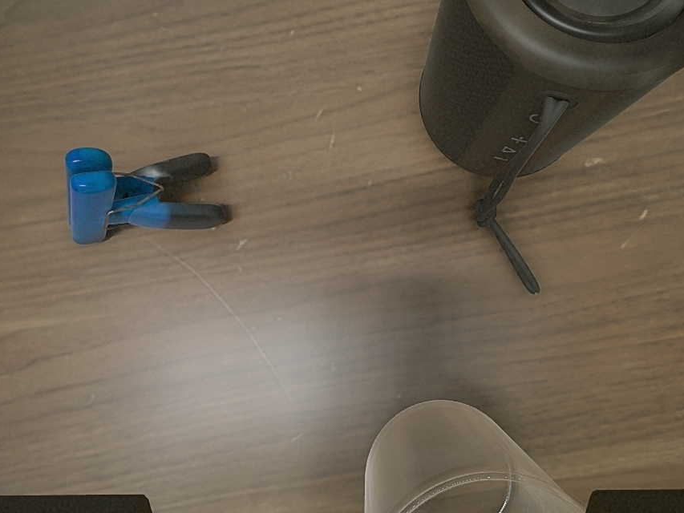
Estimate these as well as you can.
Which is the far one, the black speaker at pixel column 591, row 54 or the blue bag clip at pixel column 109, row 199?
The blue bag clip

How far from the camera would you say the spot at column 585, row 46 is in cm?
11.5 cm

From where this photo was taken, how far away is the spot at column 18, row 361 in cm?
22.2 cm

Is the separation between the spot at column 63, row 437 and the camera under 50 cm? Yes or no?
Yes

Where along the depth axis is the spot at column 119, row 55, counting from the camera in cm?
23.3 cm

the spot at column 479, row 74 or the spot at column 41, row 69 nearer to camera
The spot at column 479, row 74

Find the distance between the spot at column 537, row 393 and the camera. (in cm)
20.6 cm

Based on this photo, what's the distance between the blue bag clip at pixel column 109, row 199 and the black speaker at pixel column 591, row 54 in cm?
16.5 cm

